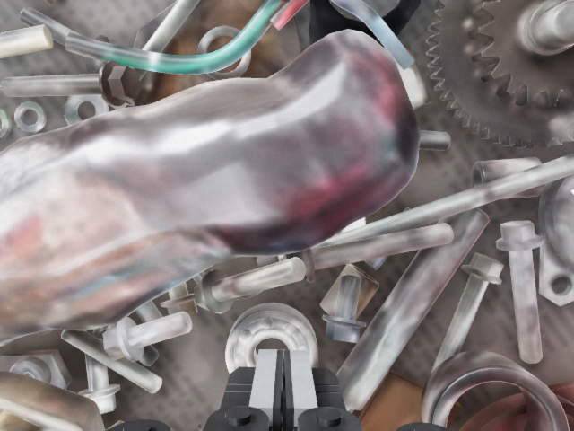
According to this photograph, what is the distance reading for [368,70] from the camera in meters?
0.123

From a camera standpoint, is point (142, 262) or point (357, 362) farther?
point (357, 362)

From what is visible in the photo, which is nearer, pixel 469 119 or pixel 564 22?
pixel 564 22

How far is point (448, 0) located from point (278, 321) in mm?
106

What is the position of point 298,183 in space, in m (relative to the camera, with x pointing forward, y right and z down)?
(0.122, 0.003, -0.007)

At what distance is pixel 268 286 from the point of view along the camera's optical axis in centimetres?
14.4

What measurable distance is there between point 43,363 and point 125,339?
1.36 inches

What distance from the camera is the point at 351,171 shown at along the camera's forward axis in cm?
12.2

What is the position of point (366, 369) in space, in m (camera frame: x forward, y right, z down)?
(0.162, 0.024, 0.046)

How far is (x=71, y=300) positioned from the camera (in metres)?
0.134

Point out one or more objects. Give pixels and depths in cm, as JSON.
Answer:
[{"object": "washer", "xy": [202, 47], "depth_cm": 15.9}, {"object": "flange bolt", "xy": [365, 250], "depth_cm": 14.9}]

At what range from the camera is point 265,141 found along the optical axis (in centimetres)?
12.1

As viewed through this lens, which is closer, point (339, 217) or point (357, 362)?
point (339, 217)

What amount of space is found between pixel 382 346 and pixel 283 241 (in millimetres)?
57

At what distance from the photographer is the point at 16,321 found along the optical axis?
13.8 centimetres

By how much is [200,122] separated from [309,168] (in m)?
0.028

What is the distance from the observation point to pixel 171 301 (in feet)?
0.525

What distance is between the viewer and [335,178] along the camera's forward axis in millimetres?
122
